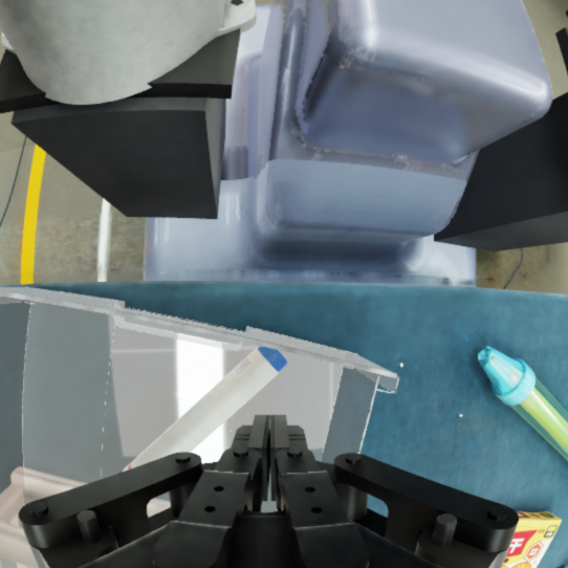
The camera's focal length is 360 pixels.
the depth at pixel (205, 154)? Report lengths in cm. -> Roughly 28.2 cm
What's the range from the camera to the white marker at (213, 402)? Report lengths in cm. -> Roughly 17.7 cm
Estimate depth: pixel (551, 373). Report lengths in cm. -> Roughly 24.2 cm
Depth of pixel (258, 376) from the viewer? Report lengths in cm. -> Roughly 18.0 cm
